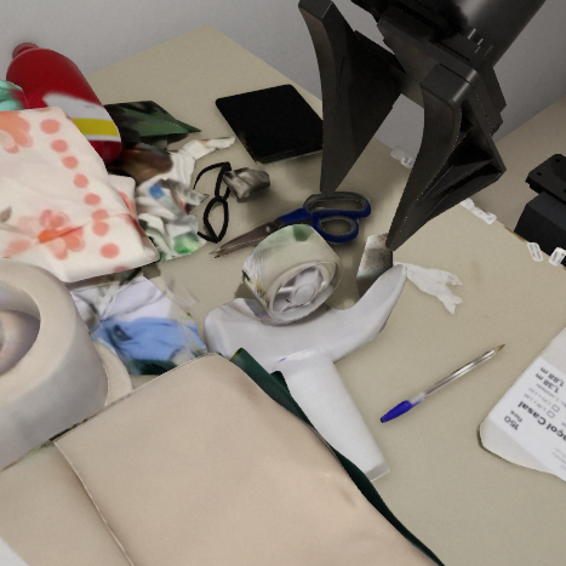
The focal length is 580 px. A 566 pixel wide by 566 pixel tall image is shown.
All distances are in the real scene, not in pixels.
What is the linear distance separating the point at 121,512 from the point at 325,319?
295 mm

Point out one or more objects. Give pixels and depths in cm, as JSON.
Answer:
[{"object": "blue handled scissors", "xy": [239, 241], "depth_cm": 65.3}, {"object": "white roll", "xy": [10, 416], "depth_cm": 34.3}, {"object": "flat black slab", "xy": [263, 126], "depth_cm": 77.5}, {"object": "white cloth", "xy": [32, 188], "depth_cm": 56.0}]

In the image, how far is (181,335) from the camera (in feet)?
1.90

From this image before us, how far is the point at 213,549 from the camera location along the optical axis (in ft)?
0.93

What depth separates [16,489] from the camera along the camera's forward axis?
328 mm

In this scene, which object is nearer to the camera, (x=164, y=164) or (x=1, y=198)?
(x=1, y=198)

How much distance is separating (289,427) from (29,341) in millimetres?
174

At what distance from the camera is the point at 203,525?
29.5 centimetres

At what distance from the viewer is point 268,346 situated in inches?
21.26

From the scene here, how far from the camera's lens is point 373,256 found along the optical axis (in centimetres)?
56.2

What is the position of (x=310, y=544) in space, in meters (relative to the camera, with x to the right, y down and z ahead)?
(0.014, 0.136, 0.293)

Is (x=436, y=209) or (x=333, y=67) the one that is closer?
(x=333, y=67)

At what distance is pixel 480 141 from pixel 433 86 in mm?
59

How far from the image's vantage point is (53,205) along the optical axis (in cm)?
55.9

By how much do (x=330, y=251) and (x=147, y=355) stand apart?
0.20 meters

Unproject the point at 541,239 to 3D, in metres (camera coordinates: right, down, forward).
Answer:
(0.319, -0.053, 0.713)

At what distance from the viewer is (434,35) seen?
0.885ft

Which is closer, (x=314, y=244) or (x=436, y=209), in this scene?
(x=436, y=209)
